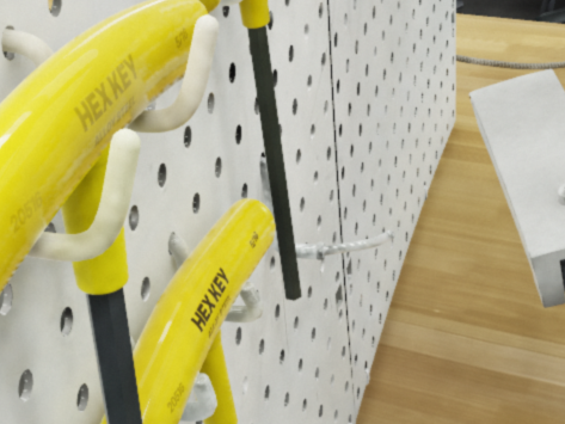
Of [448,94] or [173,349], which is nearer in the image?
[173,349]

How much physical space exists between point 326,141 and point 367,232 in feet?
0.437

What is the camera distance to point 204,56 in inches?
8.93

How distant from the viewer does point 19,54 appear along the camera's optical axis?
23.9 cm

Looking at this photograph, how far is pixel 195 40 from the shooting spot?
0.226 metres

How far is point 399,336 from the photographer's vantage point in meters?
0.740

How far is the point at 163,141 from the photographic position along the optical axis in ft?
1.116

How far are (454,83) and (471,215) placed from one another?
0.514ft

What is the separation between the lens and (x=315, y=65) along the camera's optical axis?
0.520 m

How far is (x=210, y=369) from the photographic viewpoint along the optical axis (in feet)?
1.089

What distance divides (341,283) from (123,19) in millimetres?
390

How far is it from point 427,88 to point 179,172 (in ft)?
1.718

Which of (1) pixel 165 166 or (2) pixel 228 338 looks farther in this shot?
(2) pixel 228 338

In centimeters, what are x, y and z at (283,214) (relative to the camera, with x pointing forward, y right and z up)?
(41.1, 0.0, -0.1)

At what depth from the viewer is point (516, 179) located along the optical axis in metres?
0.427

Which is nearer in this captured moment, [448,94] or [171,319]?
[171,319]

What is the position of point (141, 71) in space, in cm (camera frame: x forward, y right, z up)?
(22.3, -2.9, 2.9)
